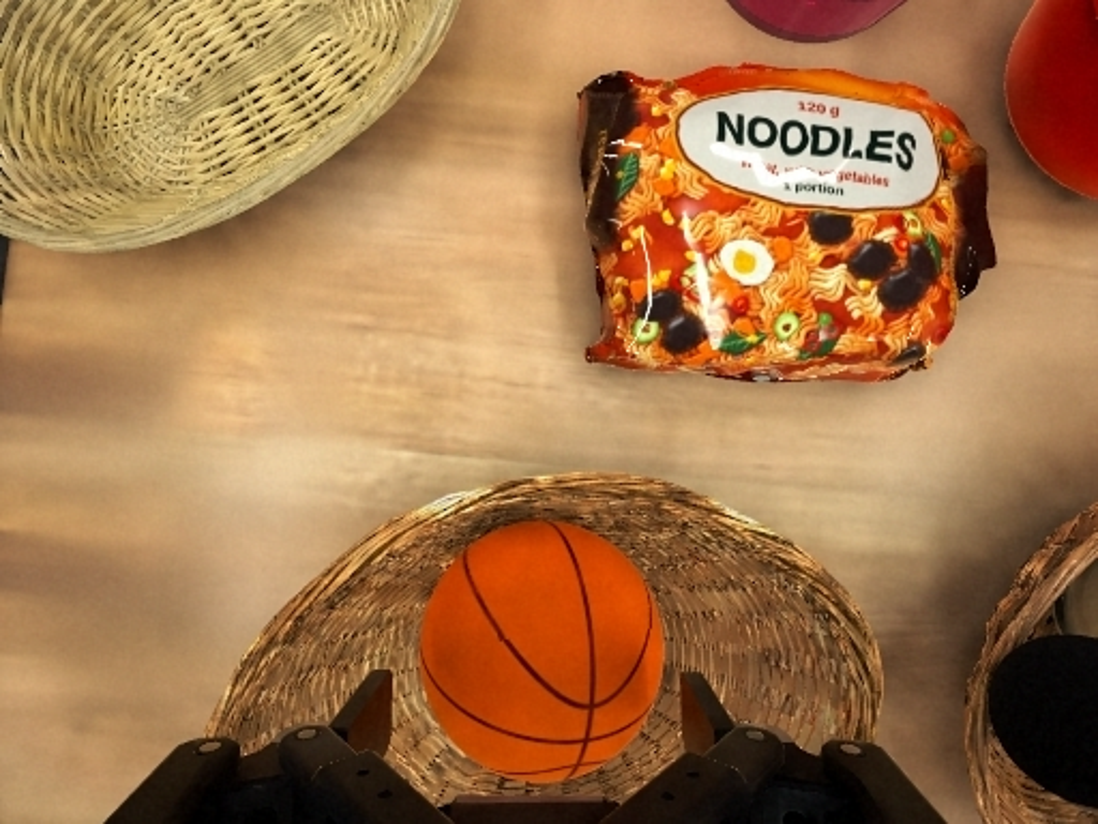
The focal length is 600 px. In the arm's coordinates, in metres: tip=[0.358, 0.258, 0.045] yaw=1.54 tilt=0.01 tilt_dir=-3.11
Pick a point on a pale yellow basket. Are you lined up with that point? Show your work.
Pale yellow basket: at (179, 116)
Going straight down, the gripper lands at: (540, 616)
Error right in the picture ≈ -0.165 m
Error up in the picture ≈ 0.227 m
Picture right, in the arm's axes = (cos(yaw), sin(yaw)) = (cos(1.54), sin(1.54)) = (0.031, 1.000)
Picture up, in the arm's axes = (-sin(yaw), cos(yaw)) = (-1.000, 0.031)
Move = error right × picture right + error up × picture up = -0.165 × (0.031, 1.000) + 0.227 × (-1.000, 0.031) = (-0.232, -0.158) m
Goal = tip + move = (0.358, 0.258) + (-0.232, -0.158) = (0.126, 0.100) m
Length of the move = √((-0.232)² + (-0.158)²) = 0.281 m
Lined up (within 0.02 m)? 0.281 ≥ 0.02, so no
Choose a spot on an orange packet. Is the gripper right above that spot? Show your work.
Orange packet: at (773, 219)
Going straight down, the gripper lands at: (540, 616)
Error right in the picture ≈ 0.090 m
Error up in the picture ≈ 0.162 m
Picture right, in the arm's axes = (cos(yaw), sin(yaw)) = (cos(1.54), sin(1.54)) = (0.031, 1.000)
Picture up, in the arm's axes = (-sin(yaw), cos(yaw)) = (-1.000, 0.031)
Move = error right × picture right + error up × picture up = 0.090 × (0.031, 1.000) + 0.162 × (-1.000, 0.031) = (-0.159, 0.095) m
Goal = tip + move = (0.358, 0.258) + (-0.159, 0.095) = (0.199, 0.353) m
Length of the move = √((-0.159)² + 0.095²) = 0.185 m
Lined up (within 0.02 m)? 0.185 ≥ 0.02, so no
